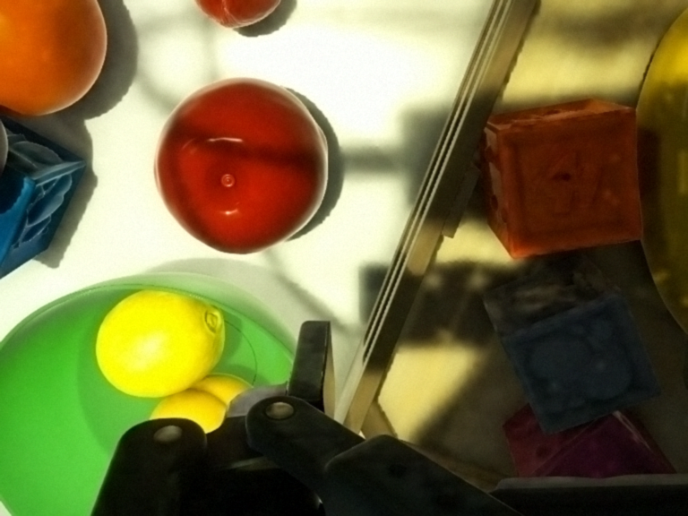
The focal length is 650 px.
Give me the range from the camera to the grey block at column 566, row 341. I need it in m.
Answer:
roughly 0.278 m
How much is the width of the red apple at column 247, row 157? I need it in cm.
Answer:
roughly 7.1 cm
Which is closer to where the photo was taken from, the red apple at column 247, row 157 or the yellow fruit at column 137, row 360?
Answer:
the red apple
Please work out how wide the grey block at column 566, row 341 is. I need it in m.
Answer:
roughly 0.054 m
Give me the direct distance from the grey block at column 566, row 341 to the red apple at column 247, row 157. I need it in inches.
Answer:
roughly 6.1 in
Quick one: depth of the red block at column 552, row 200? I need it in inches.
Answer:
roughly 10.3 in
